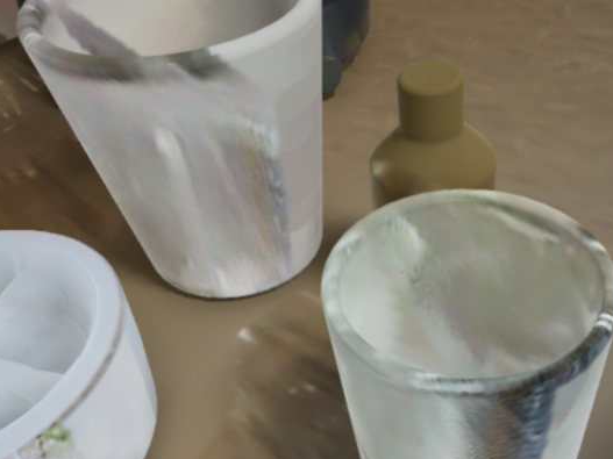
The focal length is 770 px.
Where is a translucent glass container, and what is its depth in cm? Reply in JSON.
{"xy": [527, 300], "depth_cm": 17.2}
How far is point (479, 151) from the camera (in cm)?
20.2
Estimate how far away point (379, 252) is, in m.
0.164
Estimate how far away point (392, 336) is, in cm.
18.0
